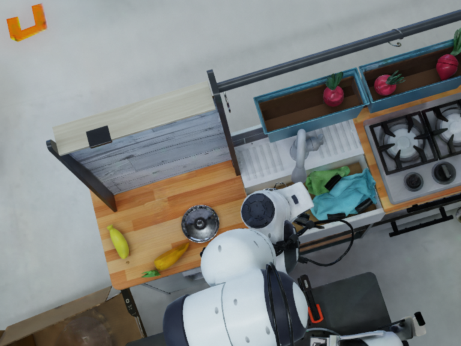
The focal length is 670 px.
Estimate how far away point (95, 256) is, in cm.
232.6
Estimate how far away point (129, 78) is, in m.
2.476
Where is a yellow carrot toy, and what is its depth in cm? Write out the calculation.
Position in the image: (159, 263)
Opposite edges: (155, 267), (188, 246)
Apparent size = √((188 - 155)² + (267 - 246)²) = 39 px
True size ≈ 9.9 cm
Distance = focal length · true size / apparent size = 670 · 9.9 / 39 = 170.1 cm
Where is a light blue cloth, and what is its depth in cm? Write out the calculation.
Position in the image: (338, 200)
Opposite edges: (311, 211), (374, 186)
Apparent size = √((374 - 311)² + (211 - 186)²) = 68 px
True size ≈ 18.2 cm
Distance = focal length · true size / apparent size = 670 · 18.2 / 68 = 179.3 cm
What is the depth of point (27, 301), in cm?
230.7
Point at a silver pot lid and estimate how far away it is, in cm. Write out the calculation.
Position in the image: (195, 221)
Opposite edges: (181, 223), (219, 223)
Apparent size = 219 - 181 = 38 px
True size ≈ 9.9 cm
Distance = focal length · true size / apparent size = 670 · 9.9 / 38 = 174.6 cm
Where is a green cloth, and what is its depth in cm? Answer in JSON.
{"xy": [328, 178], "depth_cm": 175.8}
